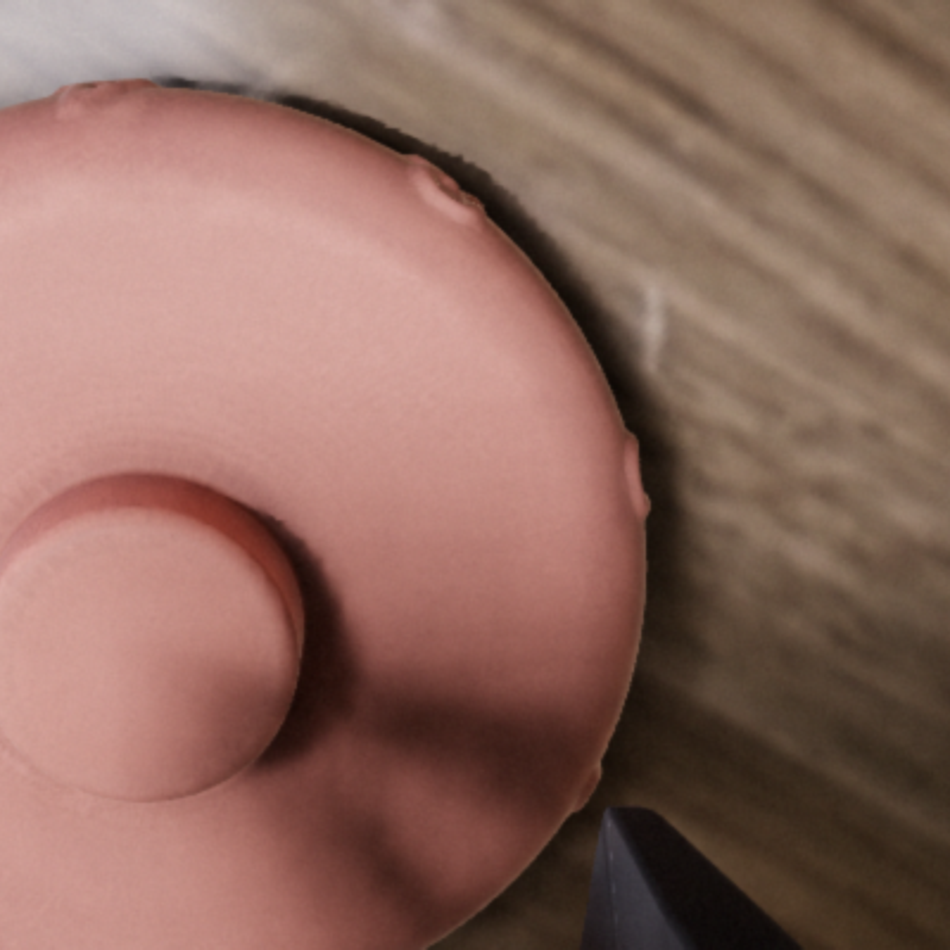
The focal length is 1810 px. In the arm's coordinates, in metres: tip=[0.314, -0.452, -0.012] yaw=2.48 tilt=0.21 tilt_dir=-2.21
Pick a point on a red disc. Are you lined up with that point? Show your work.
Red disc: pixel (288, 585)
Where the gripper would land: (281, 680)
Gap right in the image ≈ 0.001 m
Gap up in the image ≈ 0.006 m
Image right, in the arm's axes = (cos(yaw), sin(yaw)) = (cos(2.48), sin(2.48)) = (-0.789, 0.614)
Image up, in the arm's axes = (-sin(yaw), cos(yaw)) = (-0.614, -0.789)
Move = gap right × image right + gap up × image up = 0.001 × (-0.789, 0.614) + 0.006 × (-0.614, -0.789) = (-0.004, -0.004) m
New position = tip + move = (0.314, -0.452) + (-0.004, -0.004) = (0.310, -0.456) m
Distance to move = √((-0.004)² + (-0.004)²) = 0.006 m
Lined up (within 0.02 m)? 0.006 < 0.02, so yes
